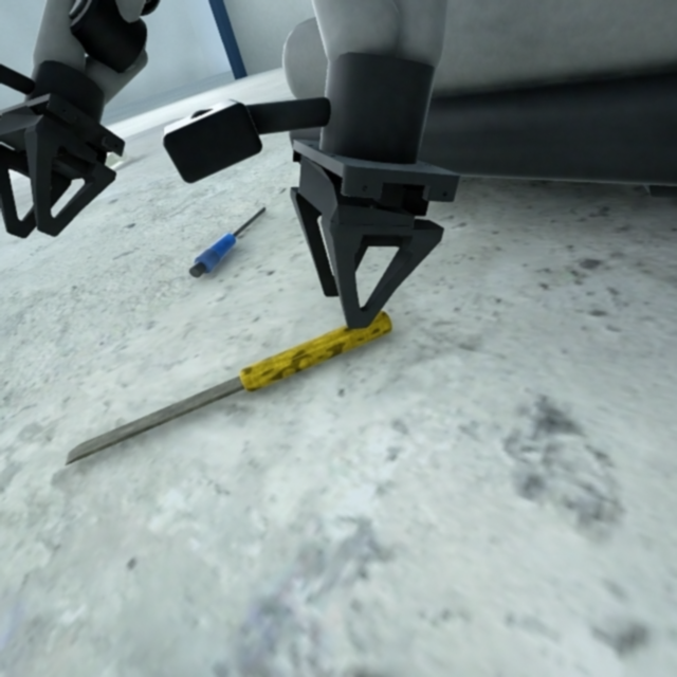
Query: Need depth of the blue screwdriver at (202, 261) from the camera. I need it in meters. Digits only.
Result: 0.449
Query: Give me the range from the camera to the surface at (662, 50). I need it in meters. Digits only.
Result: 0.241
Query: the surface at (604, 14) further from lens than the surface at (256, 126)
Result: Yes.
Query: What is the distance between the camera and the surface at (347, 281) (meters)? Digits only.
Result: 0.231
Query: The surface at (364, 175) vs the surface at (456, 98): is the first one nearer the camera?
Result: Yes.
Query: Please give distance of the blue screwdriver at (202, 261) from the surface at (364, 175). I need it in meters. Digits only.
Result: 0.310
